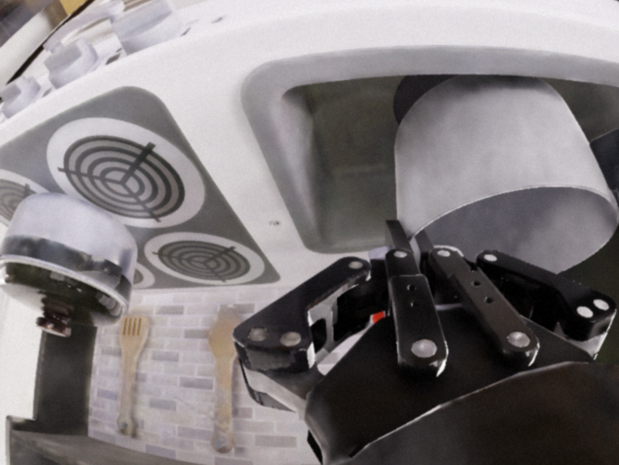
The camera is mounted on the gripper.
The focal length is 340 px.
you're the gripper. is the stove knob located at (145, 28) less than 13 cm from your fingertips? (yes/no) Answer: No.
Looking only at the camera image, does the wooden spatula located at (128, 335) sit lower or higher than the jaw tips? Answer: Lower.
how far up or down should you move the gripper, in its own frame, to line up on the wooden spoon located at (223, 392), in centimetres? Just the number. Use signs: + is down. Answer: 19.4
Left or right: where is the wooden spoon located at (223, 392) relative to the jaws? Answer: left
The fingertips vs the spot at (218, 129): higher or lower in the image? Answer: Lower.
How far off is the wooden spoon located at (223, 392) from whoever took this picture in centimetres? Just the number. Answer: 30.1
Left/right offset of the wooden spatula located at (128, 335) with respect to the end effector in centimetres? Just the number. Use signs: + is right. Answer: -29.1
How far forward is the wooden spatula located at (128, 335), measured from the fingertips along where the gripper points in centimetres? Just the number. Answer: 11.1
